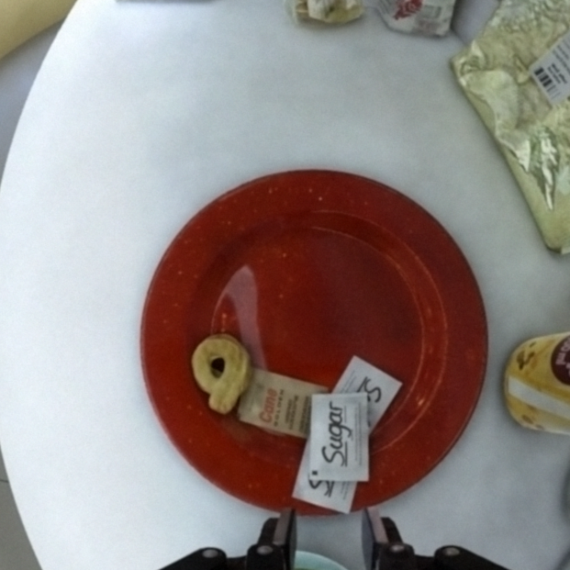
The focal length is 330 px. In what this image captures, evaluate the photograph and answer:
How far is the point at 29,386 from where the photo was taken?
0.791 feet

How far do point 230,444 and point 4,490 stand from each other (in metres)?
1.843

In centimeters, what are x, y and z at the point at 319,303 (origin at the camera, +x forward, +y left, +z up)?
(24.4, -2.6, -1.4)

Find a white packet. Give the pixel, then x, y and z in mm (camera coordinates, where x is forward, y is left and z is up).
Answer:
(335, 428), at (207, -34, -97)

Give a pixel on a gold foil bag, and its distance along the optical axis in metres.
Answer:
[544,72], 0.201 metres

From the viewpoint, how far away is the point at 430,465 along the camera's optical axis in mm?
188

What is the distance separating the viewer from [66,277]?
0.267 meters

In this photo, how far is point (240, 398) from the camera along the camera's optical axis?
8.92 inches

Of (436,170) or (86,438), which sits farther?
(436,170)

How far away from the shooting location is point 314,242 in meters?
0.258

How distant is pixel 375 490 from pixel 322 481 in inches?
1.51

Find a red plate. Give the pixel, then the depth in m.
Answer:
(371, 262), 0.251 m

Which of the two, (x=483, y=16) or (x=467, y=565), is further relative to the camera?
(x=483, y=16)

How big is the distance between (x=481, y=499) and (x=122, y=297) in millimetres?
347

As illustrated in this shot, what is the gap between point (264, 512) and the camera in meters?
0.206

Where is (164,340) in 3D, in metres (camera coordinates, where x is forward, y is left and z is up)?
(0.228, 0.088, -0.038)

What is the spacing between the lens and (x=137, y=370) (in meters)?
0.240

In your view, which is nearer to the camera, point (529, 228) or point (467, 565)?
point (467, 565)

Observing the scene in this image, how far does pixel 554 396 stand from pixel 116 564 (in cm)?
38.1

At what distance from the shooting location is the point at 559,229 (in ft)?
0.753
